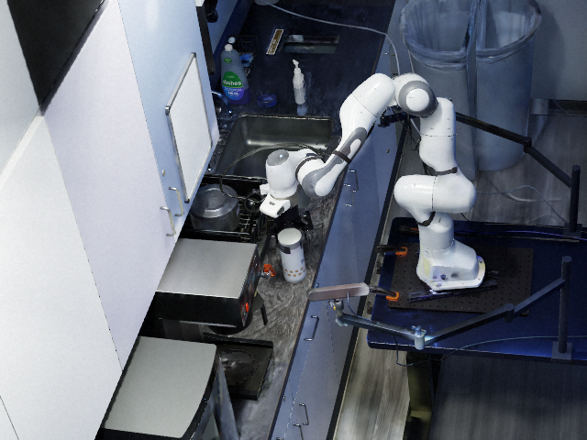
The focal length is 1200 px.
Q: If I'm looking through this camera, how far away is the white canister @ [293, 246]?
A: 3.84 metres
Q: Tell me how far into the scene the spot at [558, 269] sits, measured from the camera.
A: 3.99 metres
Q: How do the spot at [46, 98] and the spot at [136, 162] compare, which is closer to the camera?
A: the spot at [46, 98]
Q: Between the spot at [53, 318] and the white canister @ [293, 246], what's the distance?
A: 1.28 metres
Q: What's the additional depth of the spot at [415, 4] compared with the spot at [132, 352]?
A: 2.10 metres
Q: Quick one: depth of the white rectangular panel @ [181, 139]?
A: 3.43 metres
